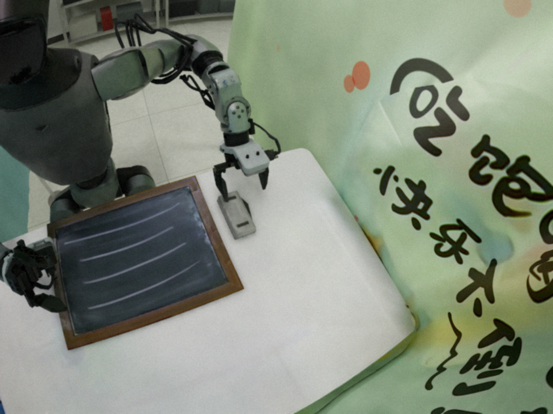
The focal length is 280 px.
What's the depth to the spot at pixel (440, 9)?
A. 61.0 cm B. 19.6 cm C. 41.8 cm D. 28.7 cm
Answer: D
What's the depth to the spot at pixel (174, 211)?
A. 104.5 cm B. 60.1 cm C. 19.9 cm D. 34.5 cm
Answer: B
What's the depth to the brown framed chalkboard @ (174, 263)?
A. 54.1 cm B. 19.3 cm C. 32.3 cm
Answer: A
